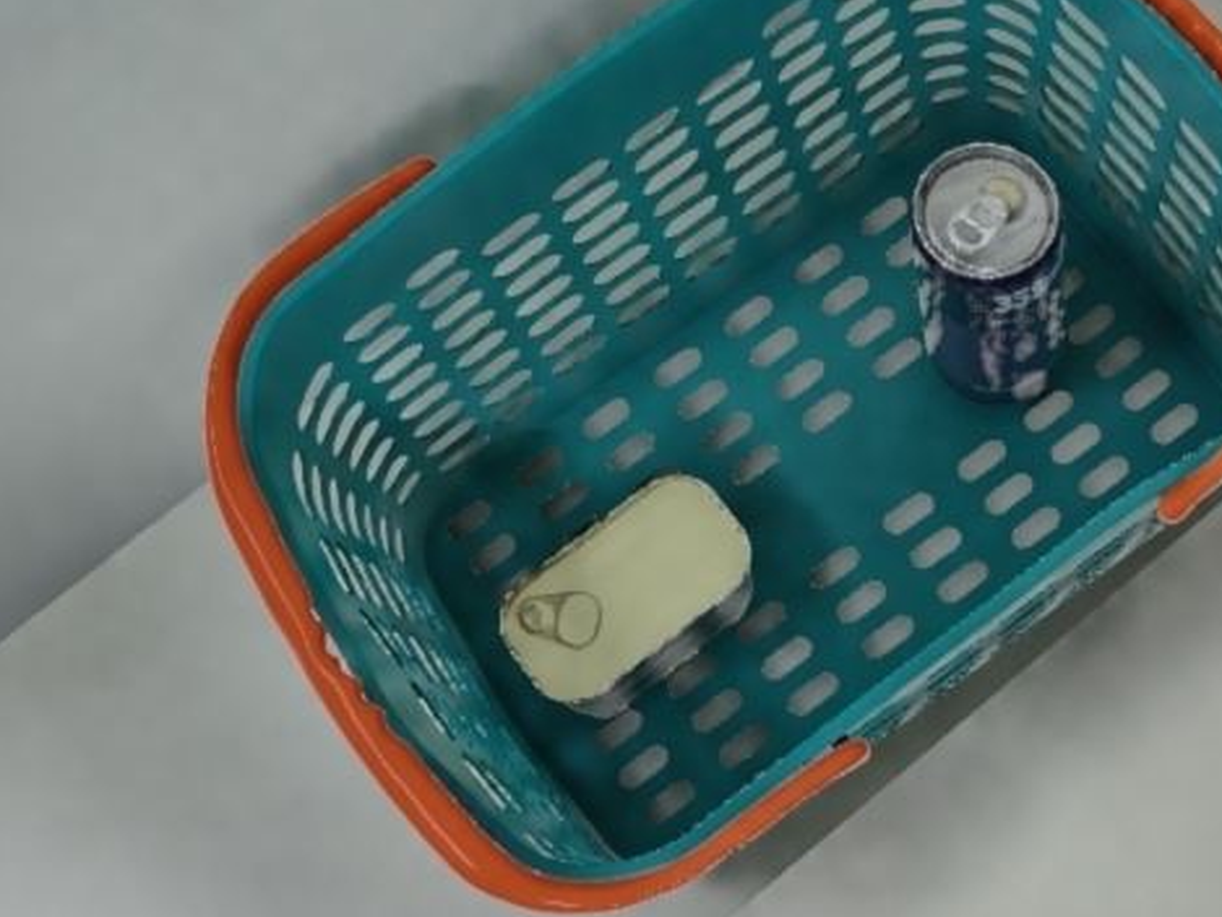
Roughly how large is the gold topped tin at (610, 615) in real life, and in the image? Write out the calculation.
Physical size ≈ 10.0 cm
Edge pixels: (531, 678), (732, 518)
Size in the image = √((732 - 531)² + (678 - 518)²) = 257 px
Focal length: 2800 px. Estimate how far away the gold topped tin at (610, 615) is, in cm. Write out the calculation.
Depth = focal length × physical size / size in the image = 2800 × 10.0 / 257 = 108.9 cm
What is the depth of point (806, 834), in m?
1.107
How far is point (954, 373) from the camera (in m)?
1.136
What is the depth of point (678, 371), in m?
1.187
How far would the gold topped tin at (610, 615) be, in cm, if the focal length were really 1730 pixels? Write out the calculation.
Depth = focal length × physical size / size in the image = 1730 × 10.0 / 257 = 67.3 cm
